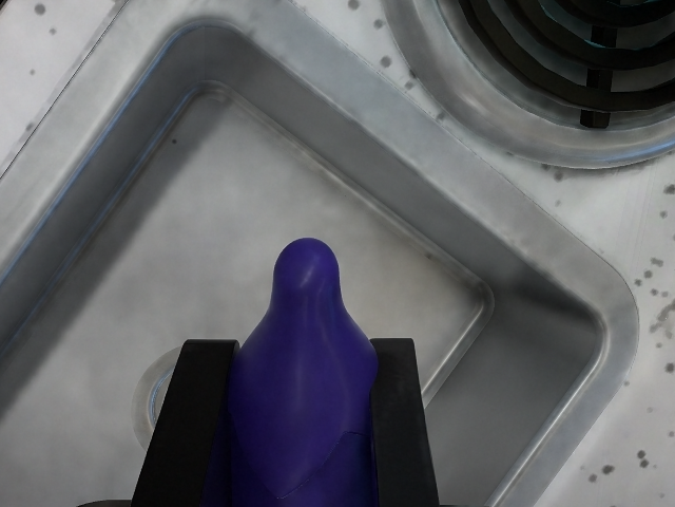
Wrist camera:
Q: Compute the norm of the vector from pixel <122, 102> to pixel <498, 182>. [cm] A rough figure will do. Answer in JSON.
A: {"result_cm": 11}
Q: 40 cm — is pixel <122, 102> closer than that to the camera? Answer in JSON.
A: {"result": true}
Q: How far do you reckon pixel <160, 306> is from pixel <515, 4> in cm? A rough figure will do. Answer in JSON.
A: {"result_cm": 16}
